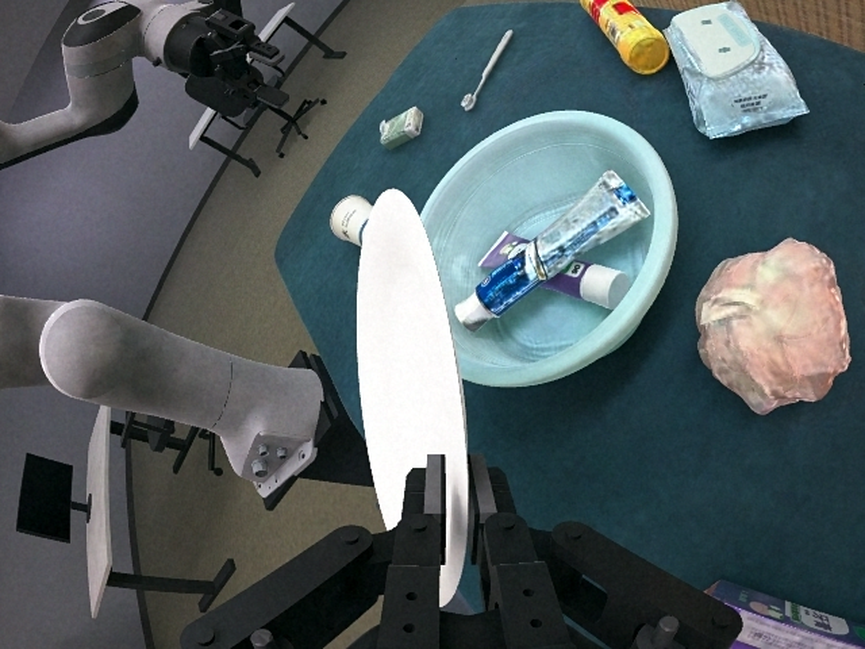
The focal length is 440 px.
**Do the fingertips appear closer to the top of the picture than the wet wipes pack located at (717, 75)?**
No.

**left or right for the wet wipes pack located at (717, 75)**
For the wet wipes pack located at (717, 75), it's right.

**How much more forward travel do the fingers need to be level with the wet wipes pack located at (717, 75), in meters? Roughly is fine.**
About 0.21 m, forward only.

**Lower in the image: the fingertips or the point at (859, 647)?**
In the image, the point at (859, 647) appears lower than the fingertips.

